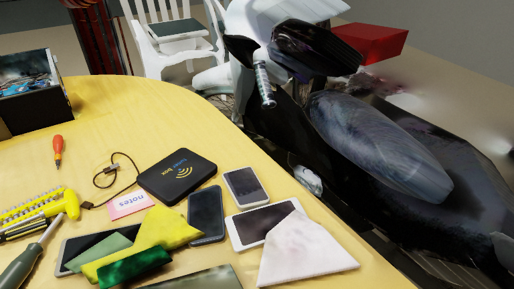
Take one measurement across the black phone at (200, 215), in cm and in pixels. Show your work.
True size ≈ 6.2 cm
Endpoints: (187, 217), (223, 214)
Size in pixels = sqrt((223 - 187)^2 + (217 - 214)^2) = 36 px
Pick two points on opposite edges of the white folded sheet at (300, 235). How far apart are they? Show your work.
True size ≈ 11.4 cm
Endpoints: (295, 209), (308, 277)
Size in pixels = sqrt((308 - 295)^2 + (277 - 209)^2) = 69 px
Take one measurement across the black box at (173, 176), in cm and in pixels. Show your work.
True size ≈ 12.7 cm
Endpoints: (150, 194), (201, 156)
Size in pixels = sqrt((201 - 150)^2 + (194 - 156)^2) = 64 px
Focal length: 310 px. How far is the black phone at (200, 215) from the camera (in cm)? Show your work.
Distance from the camera = focal length * true size / size in pixels = 310 * 6.2 / 36 = 53.4 cm
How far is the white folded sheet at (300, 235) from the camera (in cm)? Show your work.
Distance from the camera = focal length * true size / size in pixels = 310 * 11.4 / 69 = 51.2 cm
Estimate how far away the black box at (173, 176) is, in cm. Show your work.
Distance from the camera = focal length * true size / size in pixels = 310 * 12.7 / 64 = 61.5 cm
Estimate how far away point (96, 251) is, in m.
0.49
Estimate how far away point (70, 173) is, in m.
0.64
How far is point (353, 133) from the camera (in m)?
0.80
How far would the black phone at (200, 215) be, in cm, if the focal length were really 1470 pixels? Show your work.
Distance from the camera = focal length * true size / size in pixels = 1470 * 6.2 / 36 = 253.2 cm
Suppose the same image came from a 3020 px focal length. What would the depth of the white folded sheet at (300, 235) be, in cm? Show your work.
Distance from the camera = focal length * true size / size in pixels = 3020 * 11.4 / 69 = 499.0 cm
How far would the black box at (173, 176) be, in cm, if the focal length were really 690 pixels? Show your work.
Distance from the camera = focal length * true size / size in pixels = 690 * 12.7 / 64 = 136.9 cm
